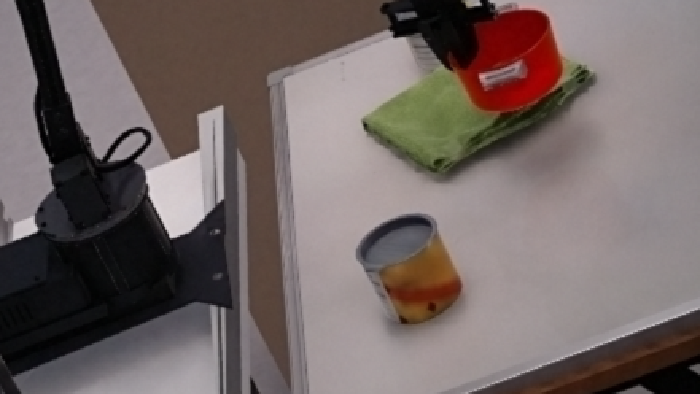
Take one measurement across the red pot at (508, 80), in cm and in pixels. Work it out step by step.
Physical size ≈ 8.4 cm
Opposite edges: (460, 82), (553, 35)
Size in pixels = √((553 − 460)² + (82 − 35)²) = 104 px
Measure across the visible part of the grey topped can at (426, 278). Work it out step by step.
Physical size ≈ 6.3 cm
Opposite edges: (380, 301), (453, 265)
Size in pixels = √((453 − 380)² + (301 − 265)²) = 81 px
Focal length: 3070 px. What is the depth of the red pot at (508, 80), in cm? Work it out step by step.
Distance from the camera = focal length × physical size ÷ size in pixels = 3070 × 8.4 ÷ 104 = 248.0 cm
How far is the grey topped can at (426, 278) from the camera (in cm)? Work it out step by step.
Distance from the camera = focal length × physical size ÷ size in pixels = 3070 × 6.3 ÷ 81 = 238.8 cm
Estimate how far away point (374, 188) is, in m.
2.567
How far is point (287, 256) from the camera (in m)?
2.532
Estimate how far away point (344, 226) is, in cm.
253.6
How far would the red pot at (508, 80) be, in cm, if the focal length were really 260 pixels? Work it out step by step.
Distance from the camera = focal length × physical size ÷ size in pixels = 260 × 8.4 ÷ 104 = 21.0 cm
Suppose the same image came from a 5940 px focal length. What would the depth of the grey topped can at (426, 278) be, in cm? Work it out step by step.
Distance from the camera = focal length × physical size ÷ size in pixels = 5940 × 6.3 ÷ 81 = 462.0 cm
